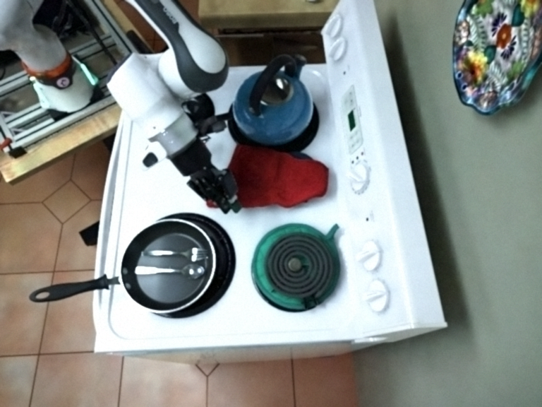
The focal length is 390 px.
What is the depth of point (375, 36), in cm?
83.9
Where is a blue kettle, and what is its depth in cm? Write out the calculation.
Pixel: (288, 115)
Edges: (266, 66), (278, 144)
Span in pixels = sqrt((278 - 266)**2 + (144 - 66)**2) = 79 px
Real span ~ 18.8 cm
Depth = focal length * real span / span in pixels = 390 * 18.8 / 79 = 92.8 cm
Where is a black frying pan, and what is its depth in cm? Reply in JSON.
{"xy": [161, 291], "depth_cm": 84.3}
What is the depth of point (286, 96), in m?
0.93
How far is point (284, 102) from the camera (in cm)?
91.9
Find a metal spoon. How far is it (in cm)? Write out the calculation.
Pixel: (197, 272)
Edges: (135, 271), (203, 271)
Span in pixels = 203 - 135 = 68 px
Real span ~ 15.3 cm
Depth = focal length * real span / span in pixels = 390 * 15.3 / 68 = 87.8 cm
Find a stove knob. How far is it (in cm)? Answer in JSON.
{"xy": [365, 258], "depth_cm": 69.5}
